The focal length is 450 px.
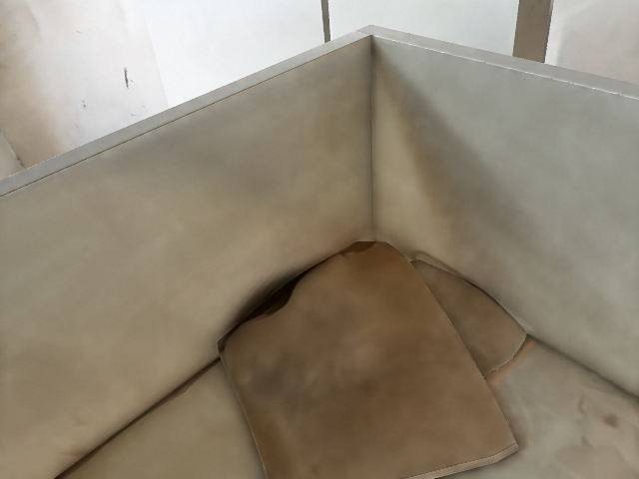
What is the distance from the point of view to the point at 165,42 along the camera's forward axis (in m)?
1.076

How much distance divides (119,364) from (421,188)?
0.281 metres

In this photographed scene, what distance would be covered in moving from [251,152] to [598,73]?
1012mm

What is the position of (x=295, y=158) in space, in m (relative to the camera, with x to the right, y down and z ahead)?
(-0.019, -0.064, 0.352)

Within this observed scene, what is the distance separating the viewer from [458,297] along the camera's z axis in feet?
1.315

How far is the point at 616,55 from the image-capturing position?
98.4 centimetres

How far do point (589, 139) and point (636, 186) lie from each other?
0.037 m

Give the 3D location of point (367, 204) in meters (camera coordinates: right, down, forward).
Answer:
(0.049, -0.036, 0.450)

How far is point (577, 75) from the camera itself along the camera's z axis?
0.863 feet

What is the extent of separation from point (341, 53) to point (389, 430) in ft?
0.919

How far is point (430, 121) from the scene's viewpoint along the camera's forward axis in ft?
1.137

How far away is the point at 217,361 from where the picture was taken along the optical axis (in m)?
0.397

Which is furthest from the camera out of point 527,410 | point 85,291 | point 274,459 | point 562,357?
point 562,357

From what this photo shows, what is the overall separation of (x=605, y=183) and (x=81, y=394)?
0.374 metres

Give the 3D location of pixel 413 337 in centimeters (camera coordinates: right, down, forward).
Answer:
(7.7, 8.1, 36.7)

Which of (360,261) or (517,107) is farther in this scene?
(360,261)

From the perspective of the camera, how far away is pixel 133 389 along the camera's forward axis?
13.71 inches

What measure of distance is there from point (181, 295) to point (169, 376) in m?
0.080

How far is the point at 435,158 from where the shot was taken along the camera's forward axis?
0.362 m

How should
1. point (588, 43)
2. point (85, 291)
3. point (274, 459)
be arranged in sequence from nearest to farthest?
point (85, 291)
point (274, 459)
point (588, 43)

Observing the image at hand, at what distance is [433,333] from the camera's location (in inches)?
14.41

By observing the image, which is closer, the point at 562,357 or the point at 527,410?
the point at 527,410
